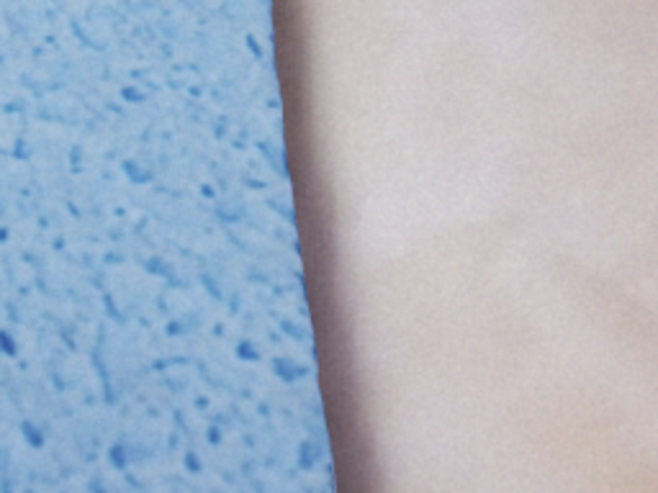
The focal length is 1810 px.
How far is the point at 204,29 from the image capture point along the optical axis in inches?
8.78

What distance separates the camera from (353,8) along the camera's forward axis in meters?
0.25

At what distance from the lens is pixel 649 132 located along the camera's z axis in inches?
9.46

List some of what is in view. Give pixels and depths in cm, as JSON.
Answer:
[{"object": "blue cleaning sponge", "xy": [104, 381], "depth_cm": 19.4}]

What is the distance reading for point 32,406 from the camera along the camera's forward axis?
0.630ft

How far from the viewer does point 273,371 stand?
0.20m

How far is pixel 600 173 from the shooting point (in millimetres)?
236

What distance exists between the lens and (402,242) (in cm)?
22.7
